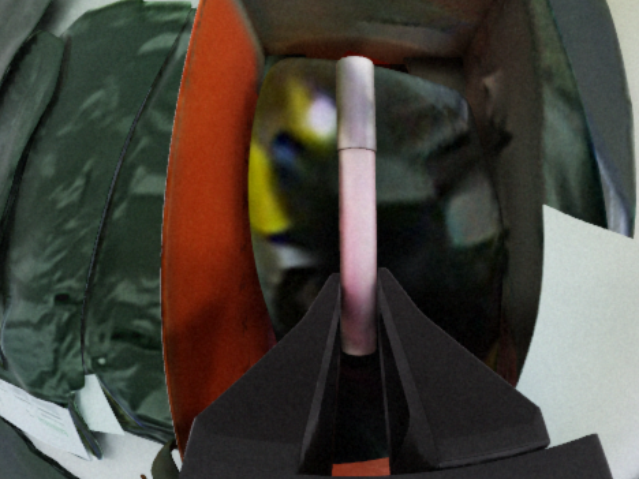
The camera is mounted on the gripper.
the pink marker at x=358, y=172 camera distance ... 10.1 cm
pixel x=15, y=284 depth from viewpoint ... 21.0 cm
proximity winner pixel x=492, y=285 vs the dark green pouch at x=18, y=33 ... pixel x=492, y=285
